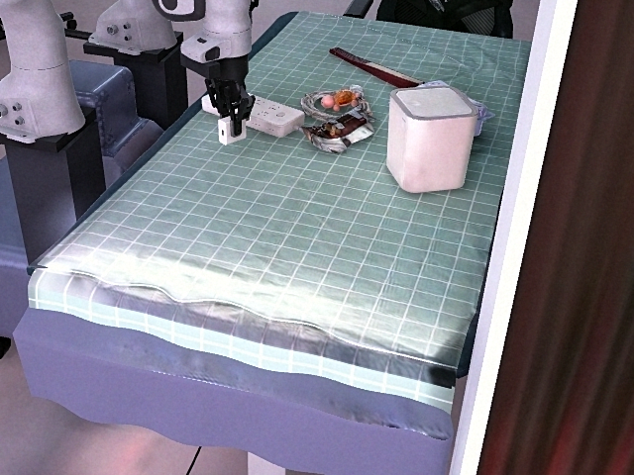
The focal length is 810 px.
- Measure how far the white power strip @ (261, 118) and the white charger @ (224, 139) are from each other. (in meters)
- About 0.14 meters.
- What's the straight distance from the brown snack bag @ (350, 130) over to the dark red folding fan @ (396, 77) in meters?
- Best guess: 0.31 meters.
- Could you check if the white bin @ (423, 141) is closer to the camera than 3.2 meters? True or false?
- True
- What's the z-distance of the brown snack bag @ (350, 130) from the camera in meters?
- Depth: 1.71 meters.
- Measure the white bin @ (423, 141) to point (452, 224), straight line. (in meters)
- Approximately 0.16 meters.
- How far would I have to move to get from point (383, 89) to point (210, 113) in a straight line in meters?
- They're about 0.43 meters apart.
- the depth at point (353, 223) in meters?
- The camera is 1.45 meters from point (353, 223).
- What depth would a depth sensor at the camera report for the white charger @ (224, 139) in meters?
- Around 1.61 meters.
